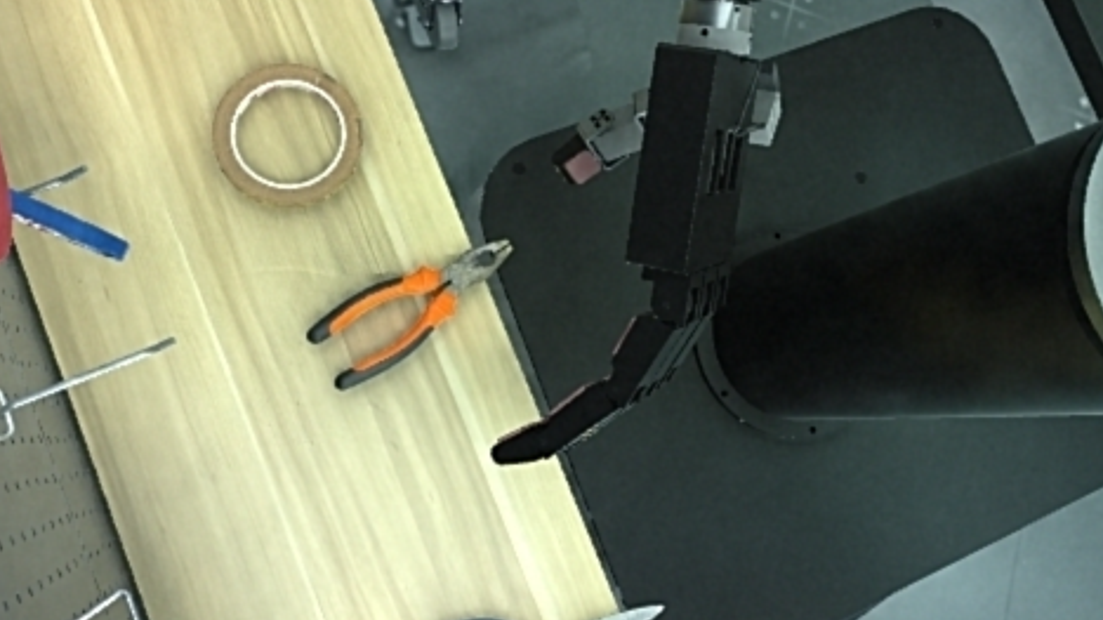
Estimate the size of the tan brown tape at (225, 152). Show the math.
Actual size ≈ 10.7 cm
Edge pixels: (212, 135), (362, 135)
Size in pixels = 362 - 212 = 150 px
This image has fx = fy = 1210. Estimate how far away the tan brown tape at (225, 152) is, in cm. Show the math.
Distance from the camera = focal length * actual size / size in pixels = 1210 * 10.7 / 150 = 86.3 cm
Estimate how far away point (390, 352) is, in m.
0.87
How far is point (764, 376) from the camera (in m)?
1.06
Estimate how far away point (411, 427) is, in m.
0.88
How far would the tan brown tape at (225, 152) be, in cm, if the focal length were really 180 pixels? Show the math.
Distance from the camera = focal length * actual size / size in pixels = 180 * 10.7 / 150 = 12.8 cm
